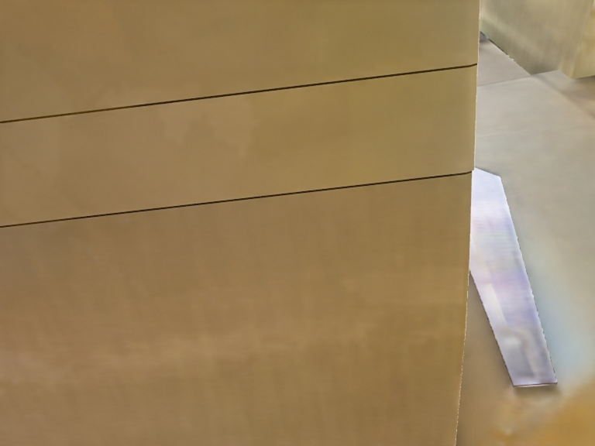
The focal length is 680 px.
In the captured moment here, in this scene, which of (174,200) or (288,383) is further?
(288,383)

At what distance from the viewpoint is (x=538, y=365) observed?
0.544 ft

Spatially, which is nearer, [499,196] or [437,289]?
[437,289]

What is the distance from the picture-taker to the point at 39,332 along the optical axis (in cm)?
10.1

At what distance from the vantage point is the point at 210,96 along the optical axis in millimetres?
81

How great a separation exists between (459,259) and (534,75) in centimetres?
22.7

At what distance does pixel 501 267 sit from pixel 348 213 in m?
0.118

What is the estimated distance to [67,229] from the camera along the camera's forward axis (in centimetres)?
9.0

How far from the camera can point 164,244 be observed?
93mm

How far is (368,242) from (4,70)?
50 millimetres

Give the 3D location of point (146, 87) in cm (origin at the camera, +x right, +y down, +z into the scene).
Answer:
(-1.8, -1.6, 8.0)

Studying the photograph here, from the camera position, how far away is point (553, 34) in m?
0.301

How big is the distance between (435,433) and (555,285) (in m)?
0.087

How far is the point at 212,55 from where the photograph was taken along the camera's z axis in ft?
0.256

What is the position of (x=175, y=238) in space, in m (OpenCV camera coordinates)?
(-0.016, 0.002, 0.092)

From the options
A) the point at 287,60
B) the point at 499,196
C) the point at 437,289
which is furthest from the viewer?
the point at 499,196

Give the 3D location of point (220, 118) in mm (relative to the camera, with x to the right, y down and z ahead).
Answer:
(-9, -13, 82)

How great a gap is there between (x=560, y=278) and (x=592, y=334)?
0.072 ft

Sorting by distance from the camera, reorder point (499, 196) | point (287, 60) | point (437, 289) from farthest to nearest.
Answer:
1. point (499, 196)
2. point (437, 289)
3. point (287, 60)

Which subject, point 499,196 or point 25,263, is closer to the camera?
point 25,263

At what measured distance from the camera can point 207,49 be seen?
3.05 inches

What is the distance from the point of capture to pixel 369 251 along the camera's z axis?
95 mm

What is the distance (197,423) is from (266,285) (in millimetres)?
33
